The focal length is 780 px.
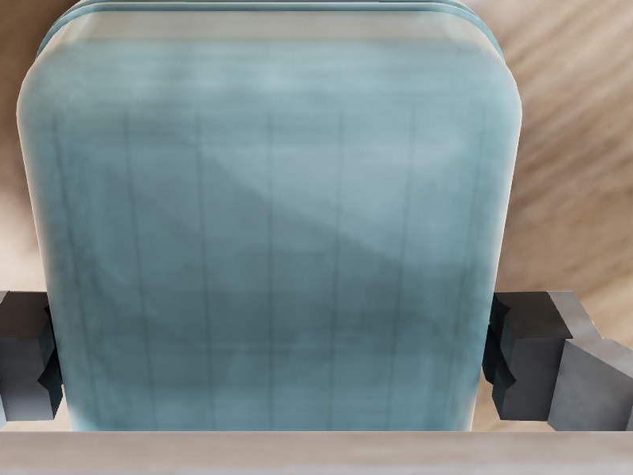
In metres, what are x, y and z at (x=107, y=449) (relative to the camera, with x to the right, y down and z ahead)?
(-0.025, 0.025, 0.091)

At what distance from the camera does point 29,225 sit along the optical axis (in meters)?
0.16

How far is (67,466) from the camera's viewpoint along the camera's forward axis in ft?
0.29

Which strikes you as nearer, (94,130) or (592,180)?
(94,130)

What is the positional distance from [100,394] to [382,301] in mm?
48

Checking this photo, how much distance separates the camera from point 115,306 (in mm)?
114

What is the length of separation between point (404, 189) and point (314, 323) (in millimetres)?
25

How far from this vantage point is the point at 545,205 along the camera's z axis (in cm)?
16.5

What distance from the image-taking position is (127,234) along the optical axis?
4.28 inches

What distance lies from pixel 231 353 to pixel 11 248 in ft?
0.23

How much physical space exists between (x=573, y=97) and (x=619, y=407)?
0.206 ft

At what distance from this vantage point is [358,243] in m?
0.11

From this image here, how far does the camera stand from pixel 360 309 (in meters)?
0.12

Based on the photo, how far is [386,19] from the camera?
0.382 feet

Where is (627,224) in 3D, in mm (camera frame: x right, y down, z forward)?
(66, -3, 169)

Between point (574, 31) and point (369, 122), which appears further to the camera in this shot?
point (574, 31)

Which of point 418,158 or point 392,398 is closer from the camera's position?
point 418,158
